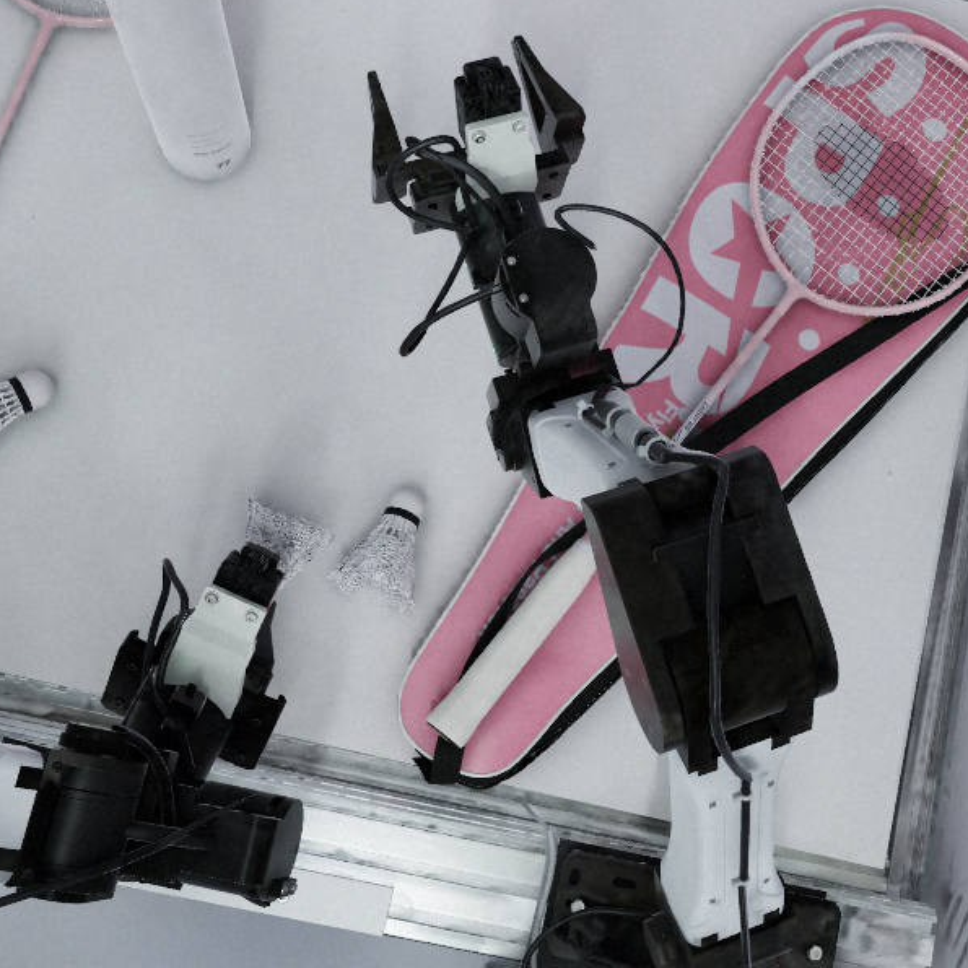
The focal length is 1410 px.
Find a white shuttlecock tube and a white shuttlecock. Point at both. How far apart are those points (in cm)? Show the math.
White shuttlecock tube: pixel (197, 83), depth ≈ 90.0 cm
White shuttlecock: pixel (283, 549), depth ≈ 91.2 cm
Difference in the image plane ≈ 30.1 cm
Depth difference = 91.2 − 90.0 = 1.2 cm
Total distance = √(difference in the image plane² + depth difference²) = √(30.1² + 1.2²) = 30.1 cm
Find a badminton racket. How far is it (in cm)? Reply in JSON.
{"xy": [793, 295], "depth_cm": 105.2}
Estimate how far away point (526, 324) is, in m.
0.819
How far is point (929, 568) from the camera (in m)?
1.074
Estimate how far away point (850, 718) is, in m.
1.040
